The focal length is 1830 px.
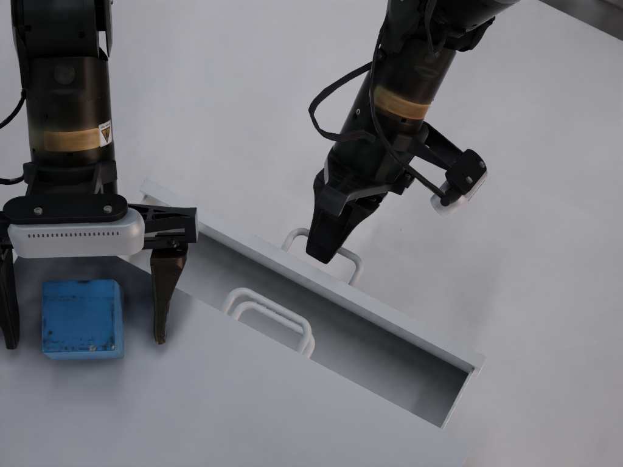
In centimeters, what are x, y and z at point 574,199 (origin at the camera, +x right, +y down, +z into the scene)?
(23.8, -3.1, 166.2)

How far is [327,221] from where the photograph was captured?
4.935 feet

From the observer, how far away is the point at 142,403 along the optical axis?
4.248 feet

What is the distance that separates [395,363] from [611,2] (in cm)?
61.2

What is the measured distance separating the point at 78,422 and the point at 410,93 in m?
0.371

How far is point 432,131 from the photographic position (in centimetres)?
148.8

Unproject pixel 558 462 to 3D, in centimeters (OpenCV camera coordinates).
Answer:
(21.8, 20.2, 162.0)

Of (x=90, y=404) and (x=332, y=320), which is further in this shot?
(x=332, y=320)

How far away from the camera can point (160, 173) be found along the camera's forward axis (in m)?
1.678

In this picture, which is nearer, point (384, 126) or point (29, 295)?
point (29, 295)

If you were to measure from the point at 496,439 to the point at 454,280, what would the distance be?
147 millimetres

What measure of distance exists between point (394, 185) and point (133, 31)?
14.02 inches

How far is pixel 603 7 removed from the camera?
1973 millimetres

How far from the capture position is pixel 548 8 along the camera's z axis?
5.559ft

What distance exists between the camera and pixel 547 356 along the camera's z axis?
5.372ft

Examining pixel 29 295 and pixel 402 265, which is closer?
pixel 29 295

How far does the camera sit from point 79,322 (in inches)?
49.44
